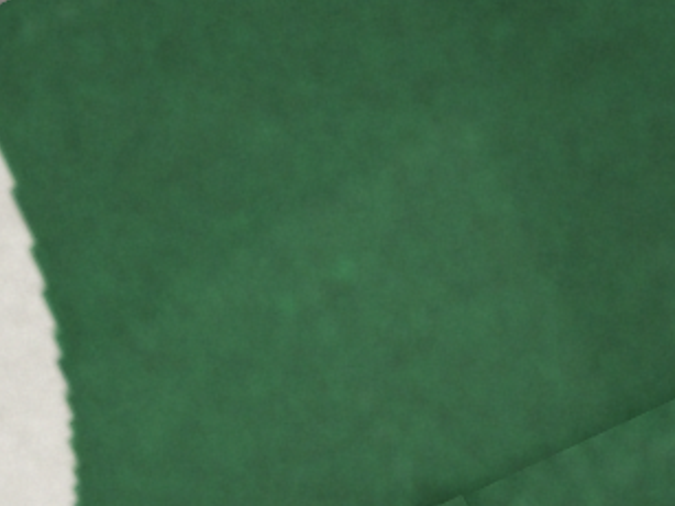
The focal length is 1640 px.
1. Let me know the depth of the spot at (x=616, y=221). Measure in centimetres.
18.2 centimetres
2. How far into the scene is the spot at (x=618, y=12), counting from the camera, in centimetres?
18.1 centimetres
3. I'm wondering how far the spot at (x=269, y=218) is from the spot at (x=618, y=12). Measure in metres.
0.045 metres
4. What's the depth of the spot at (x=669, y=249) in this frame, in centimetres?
18.1 centimetres
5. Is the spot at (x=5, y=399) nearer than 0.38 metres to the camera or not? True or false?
true
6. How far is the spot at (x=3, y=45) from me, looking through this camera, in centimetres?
18.7 centimetres
